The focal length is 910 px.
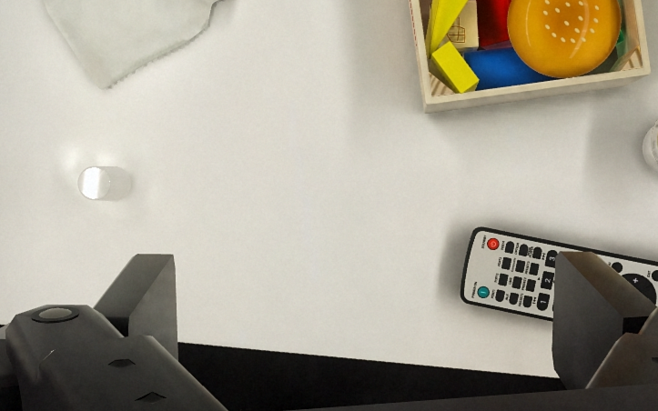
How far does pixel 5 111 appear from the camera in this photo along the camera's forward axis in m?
0.625

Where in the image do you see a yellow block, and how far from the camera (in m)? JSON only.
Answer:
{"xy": [450, 3], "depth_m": 0.532}

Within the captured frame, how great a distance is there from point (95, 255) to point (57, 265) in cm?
2.7

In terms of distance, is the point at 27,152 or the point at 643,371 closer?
the point at 643,371

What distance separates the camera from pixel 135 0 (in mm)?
613

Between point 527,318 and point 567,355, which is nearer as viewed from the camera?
point 567,355

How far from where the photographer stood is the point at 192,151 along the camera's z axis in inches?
24.15

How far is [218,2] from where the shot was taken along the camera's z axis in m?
0.611

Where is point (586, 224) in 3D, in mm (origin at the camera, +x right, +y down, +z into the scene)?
(167, 12, 590)

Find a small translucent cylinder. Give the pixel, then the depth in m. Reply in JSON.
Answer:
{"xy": [102, 185], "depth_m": 0.579}

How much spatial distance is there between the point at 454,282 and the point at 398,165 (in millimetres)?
85

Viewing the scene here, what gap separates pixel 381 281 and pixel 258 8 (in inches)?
7.83

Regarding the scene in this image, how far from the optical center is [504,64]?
22.12 inches

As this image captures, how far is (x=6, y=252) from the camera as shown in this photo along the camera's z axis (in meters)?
0.626

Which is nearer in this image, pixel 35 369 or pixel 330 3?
pixel 35 369

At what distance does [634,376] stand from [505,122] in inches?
20.65

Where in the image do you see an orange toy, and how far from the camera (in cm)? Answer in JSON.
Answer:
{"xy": [557, 25], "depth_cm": 53.6}

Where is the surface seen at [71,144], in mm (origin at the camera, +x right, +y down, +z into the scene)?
(-175, -42, 621)

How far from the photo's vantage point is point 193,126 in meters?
0.613

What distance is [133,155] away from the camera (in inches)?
24.31
